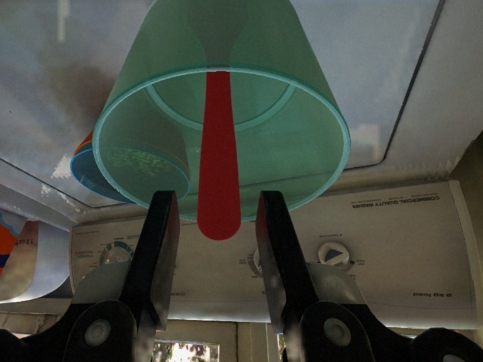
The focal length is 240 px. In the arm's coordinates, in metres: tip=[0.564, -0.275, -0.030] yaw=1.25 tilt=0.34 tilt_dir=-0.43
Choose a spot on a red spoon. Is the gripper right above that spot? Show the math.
Red spoon: pixel (224, 220)
Where the gripper would land: (221, 93)
Offset right in the image: about 0.003 m
Offset up in the image: about -0.025 m
Image right, in the arm's axes = (cos(yaw), sin(yaw)) = (cos(1.25), sin(1.25)) = (0.315, 0.949)
Image up, in the arm's axes = (-sin(yaw), cos(yaw)) = (-0.949, 0.315)
Move = offset right * image right + offset up * image up = 0.003 * (0.315, 0.949) + (-0.025) * (-0.949, 0.315) = (0.025, -0.005) m
New position = tip + move = (0.564, -0.275) + (0.025, -0.005) = (0.589, -0.280) m
Length of the move = sqrt(0.025^2 + (-0.005)^2) = 0.025 m
Lined up (within 0.02 m)? 0.025 >= 0.02, so no
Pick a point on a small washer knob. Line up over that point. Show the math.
Small washer knob: pixel (332, 257)
Where the gripper would land: (221, 93)
Offset right in the image: about 0.156 m
Offset up in the image: about -0.253 m
Image right, in the arm's axes = (cos(yaw), sin(yaw)) = (cos(1.25), sin(1.25)) = (0.315, 0.949)
Image up, in the arm's axes = (-sin(yaw), cos(yaw)) = (-0.949, 0.315)
Move = offset right * image right + offset up * image up = 0.156 * (0.315, 0.949) + (-0.253) * (-0.949, 0.315) = (0.289, 0.068) m
New position = tip + move = (0.564, -0.275) + (0.289, 0.068) = (0.853, -0.207) m
Length of the move = sqrt(0.289^2 + 0.068^2) = 0.297 m
Lined up before moving (within 0.02 m)? 0.297 >= 0.02, so no
